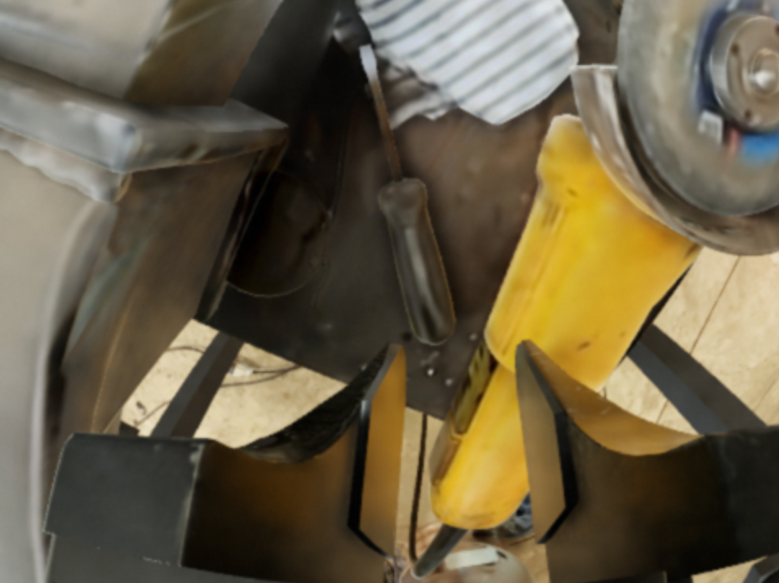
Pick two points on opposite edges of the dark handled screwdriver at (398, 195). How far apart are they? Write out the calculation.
True span ≈ 2.0 cm
Edge pixels: (378, 200), (425, 189)
Apparent span = √((425 − 378)² + (200 − 189)²) = 48 px
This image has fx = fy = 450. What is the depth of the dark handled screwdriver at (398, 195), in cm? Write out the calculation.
Depth = focal length × true span / apparent span = 450 × 2.0 / 48 = 18.8 cm
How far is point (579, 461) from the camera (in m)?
0.08
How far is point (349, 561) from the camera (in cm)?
8.2
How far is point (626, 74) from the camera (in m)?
0.10
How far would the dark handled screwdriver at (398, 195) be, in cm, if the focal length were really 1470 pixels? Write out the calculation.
Depth = focal length × true span / apparent span = 1470 × 2.0 / 48 = 61.2 cm
